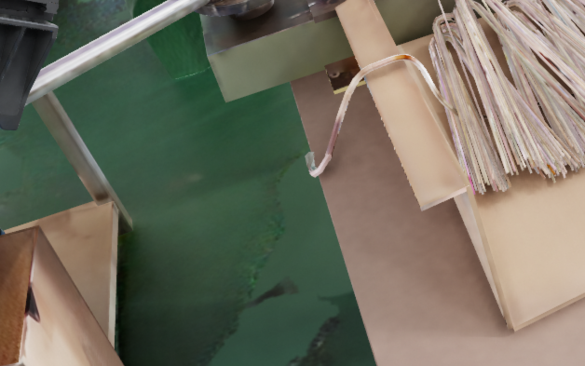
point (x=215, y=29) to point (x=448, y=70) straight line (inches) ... 7.9
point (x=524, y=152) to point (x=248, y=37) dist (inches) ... 10.2
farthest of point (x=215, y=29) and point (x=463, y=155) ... point (x=215, y=29)
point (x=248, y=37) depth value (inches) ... 28.5
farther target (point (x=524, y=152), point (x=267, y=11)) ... point (x=267, y=11)
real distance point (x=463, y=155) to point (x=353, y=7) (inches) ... 6.3
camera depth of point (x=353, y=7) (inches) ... 27.3
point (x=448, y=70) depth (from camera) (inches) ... 26.0
